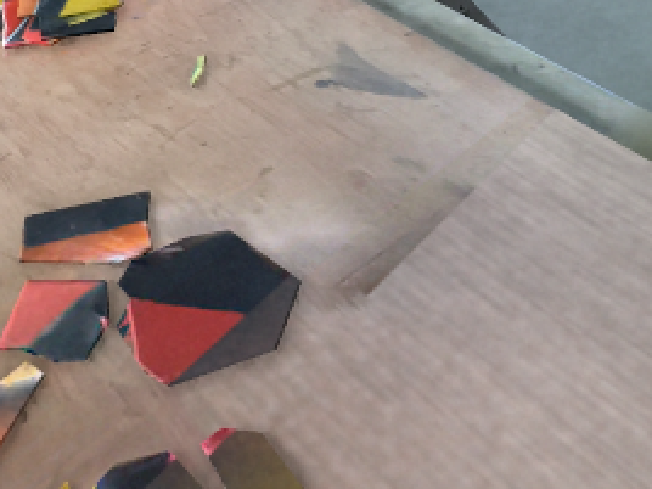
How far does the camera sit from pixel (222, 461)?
15 inches
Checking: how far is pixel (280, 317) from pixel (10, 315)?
5 inches
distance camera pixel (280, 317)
17 inches
